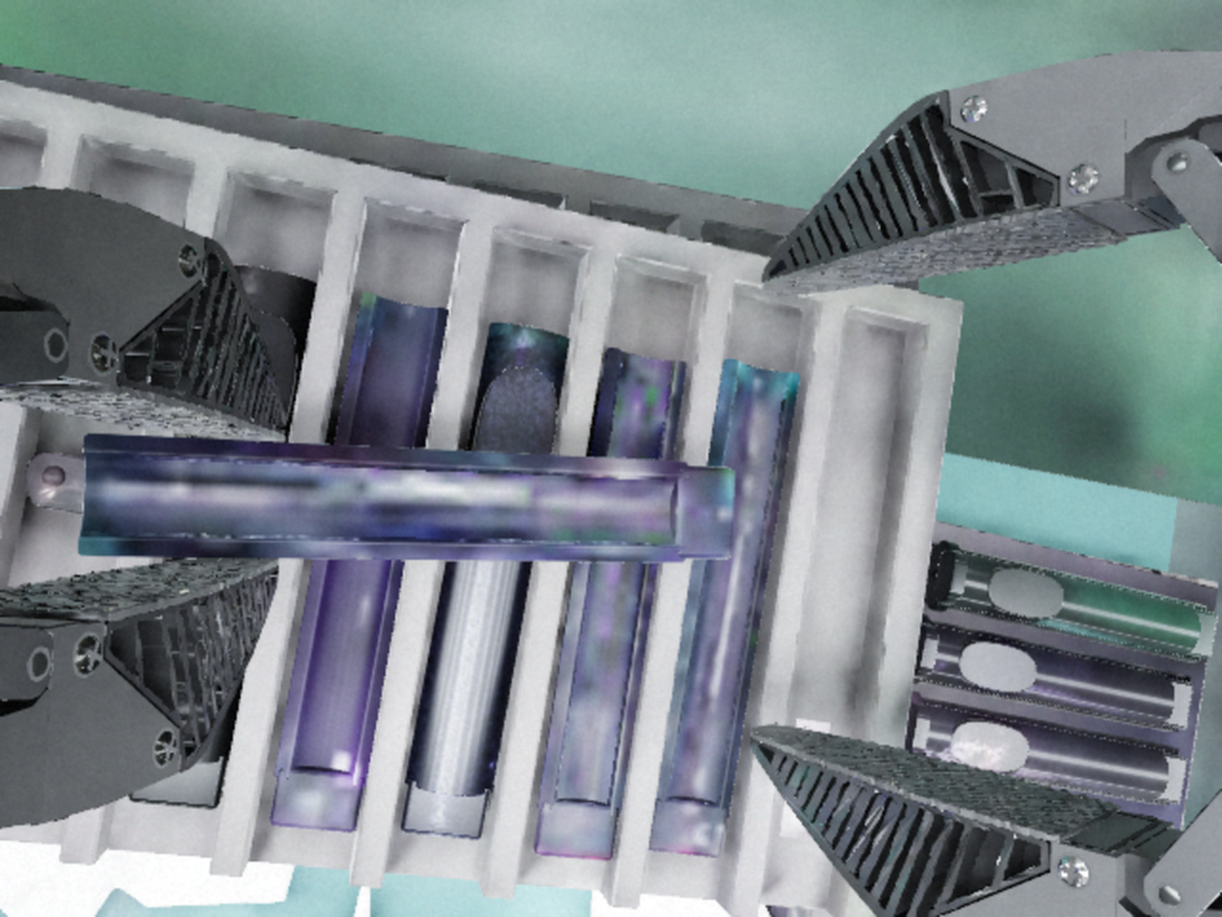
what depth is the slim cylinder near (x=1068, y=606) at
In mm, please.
438 millimeters
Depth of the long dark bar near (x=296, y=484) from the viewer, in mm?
201 millimeters
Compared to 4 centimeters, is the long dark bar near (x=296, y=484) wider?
no
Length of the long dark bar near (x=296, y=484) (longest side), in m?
0.129 meters
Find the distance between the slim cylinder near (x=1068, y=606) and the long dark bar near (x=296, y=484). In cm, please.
35.3 centimeters
